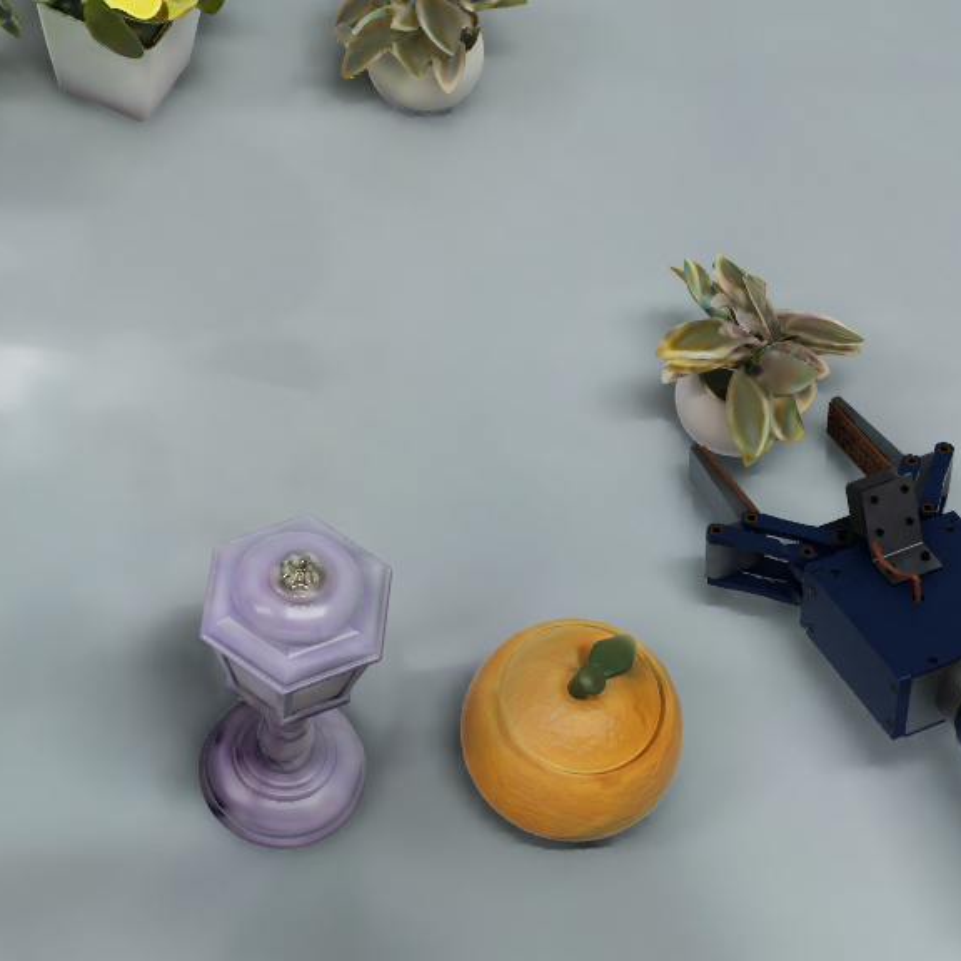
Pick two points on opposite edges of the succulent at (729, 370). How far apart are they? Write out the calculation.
True size ≈ 7.8 cm
Endpoints: (691, 436), (769, 302)
Size in the image = √((769 - 691)² + (436 - 302)²) = 155 px
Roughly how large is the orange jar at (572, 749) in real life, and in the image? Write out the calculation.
True size ≈ 9.9 cm
Endpoints: (572, 617), (572, 840)
Size in the image = 840 - 617 = 223 px
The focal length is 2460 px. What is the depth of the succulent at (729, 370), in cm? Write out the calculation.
Depth = focal length · true size / size in the image = 2460 · 7.8 / 155 = 123.8 cm
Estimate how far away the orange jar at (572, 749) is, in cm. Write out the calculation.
Depth = focal length · true size / size in the image = 2460 · 9.9 / 223 = 109.2 cm
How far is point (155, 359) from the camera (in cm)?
122.8
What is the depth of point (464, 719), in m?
1.100
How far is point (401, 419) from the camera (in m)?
1.223
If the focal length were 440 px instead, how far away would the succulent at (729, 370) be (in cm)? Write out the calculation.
Depth = focal length · true size / size in the image = 440 · 7.8 / 155 = 22.1 cm
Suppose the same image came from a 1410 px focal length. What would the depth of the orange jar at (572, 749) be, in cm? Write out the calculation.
Depth = focal length · true size / size in the image = 1410 · 9.9 / 223 = 62.6 cm
